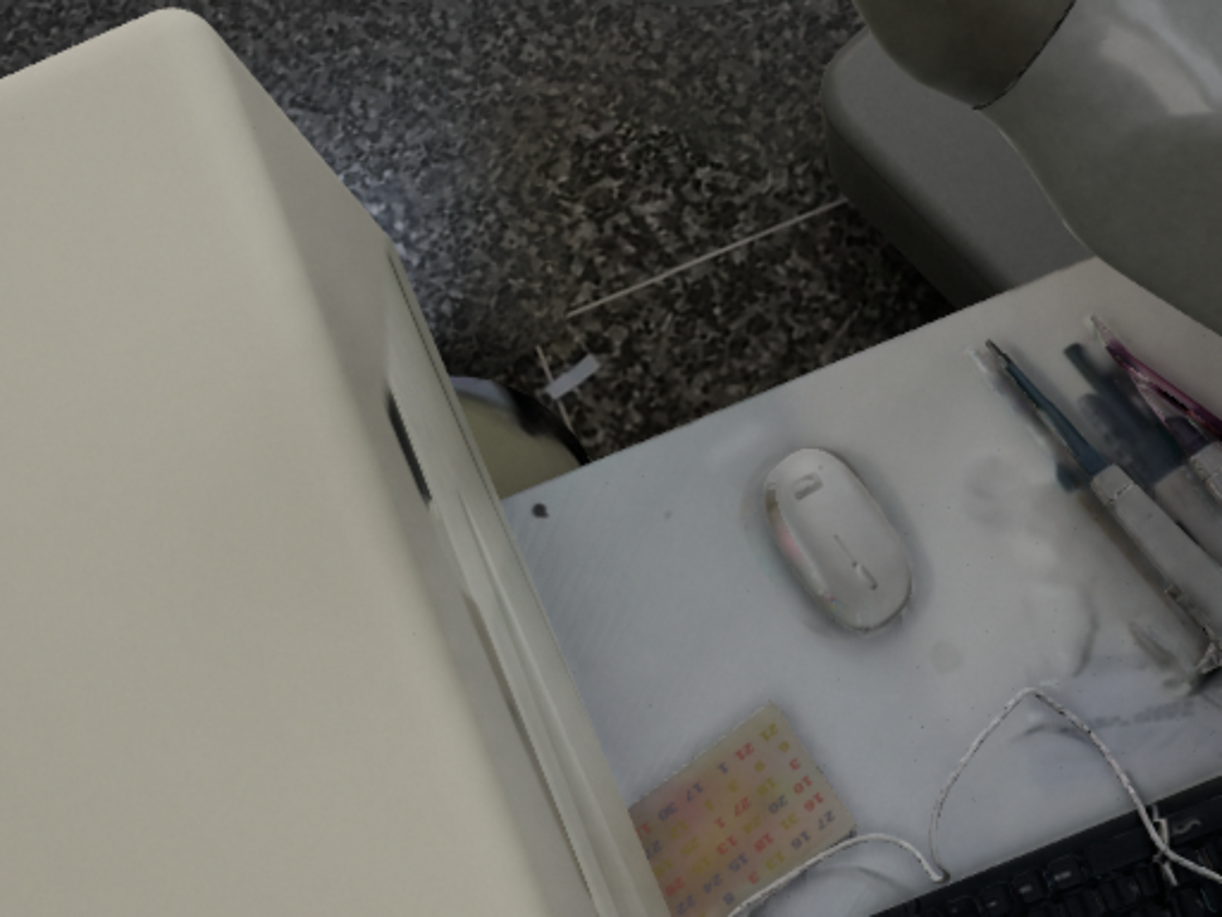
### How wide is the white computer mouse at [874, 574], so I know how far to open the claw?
About 58 mm

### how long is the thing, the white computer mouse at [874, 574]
About 104 mm

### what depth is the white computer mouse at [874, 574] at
About 1095 mm

